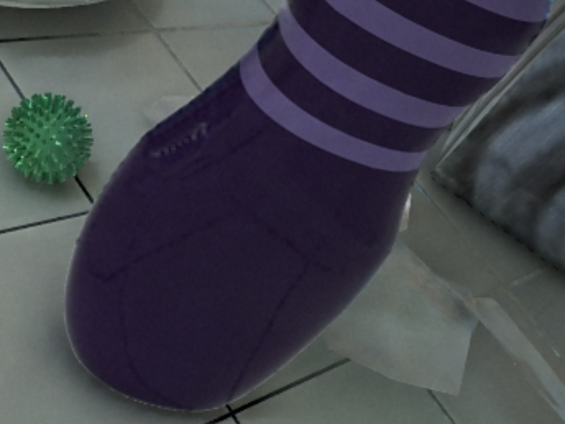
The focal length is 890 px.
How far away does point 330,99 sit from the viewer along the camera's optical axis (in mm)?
247

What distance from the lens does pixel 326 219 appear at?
280 mm

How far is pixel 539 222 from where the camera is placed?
55.3 centimetres

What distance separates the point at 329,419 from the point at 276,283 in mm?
113

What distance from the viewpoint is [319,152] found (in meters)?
0.260

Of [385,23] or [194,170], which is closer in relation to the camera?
[385,23]

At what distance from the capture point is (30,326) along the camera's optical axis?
13.43 inches

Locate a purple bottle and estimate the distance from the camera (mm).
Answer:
(191, 227), 282 mm

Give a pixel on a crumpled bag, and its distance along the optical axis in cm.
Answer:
[426, 313], 40.4 cm

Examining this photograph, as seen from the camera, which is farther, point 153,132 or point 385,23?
point 153,132

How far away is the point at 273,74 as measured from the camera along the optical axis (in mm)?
253

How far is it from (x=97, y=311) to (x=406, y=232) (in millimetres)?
243

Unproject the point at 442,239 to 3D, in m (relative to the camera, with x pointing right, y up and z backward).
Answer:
(0.091, -0.016, -0.527)

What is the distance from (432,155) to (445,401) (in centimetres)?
19.5

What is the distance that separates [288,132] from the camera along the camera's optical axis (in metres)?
0.257

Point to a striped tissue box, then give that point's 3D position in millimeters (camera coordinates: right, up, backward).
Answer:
(552, 179), at (154, 17, -537)

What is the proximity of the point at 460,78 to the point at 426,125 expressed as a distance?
0.055ft

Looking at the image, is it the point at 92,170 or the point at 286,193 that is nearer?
the point at 286,193

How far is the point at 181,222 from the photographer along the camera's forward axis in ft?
0.922

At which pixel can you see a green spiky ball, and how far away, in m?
(61,138), 0.377 m

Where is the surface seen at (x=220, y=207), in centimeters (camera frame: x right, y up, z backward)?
(-1.9, 0.1, -27.6)
